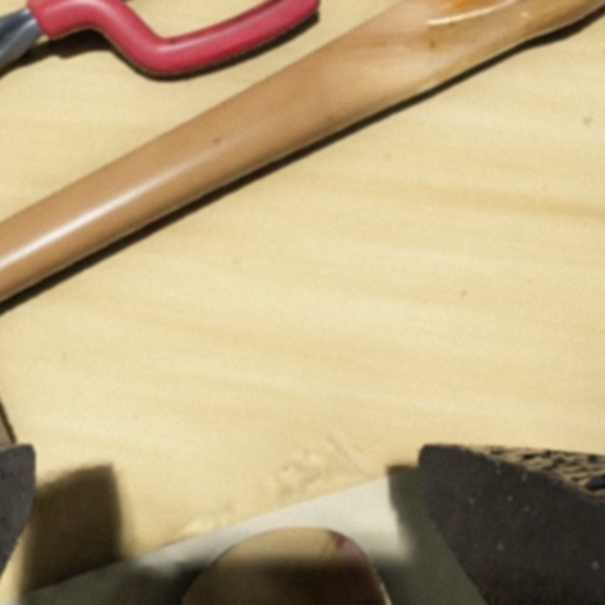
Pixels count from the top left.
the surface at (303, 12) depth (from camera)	22.0 centimetres
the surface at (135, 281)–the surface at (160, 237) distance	1.6 centimetres
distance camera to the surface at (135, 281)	20.6 centimetres
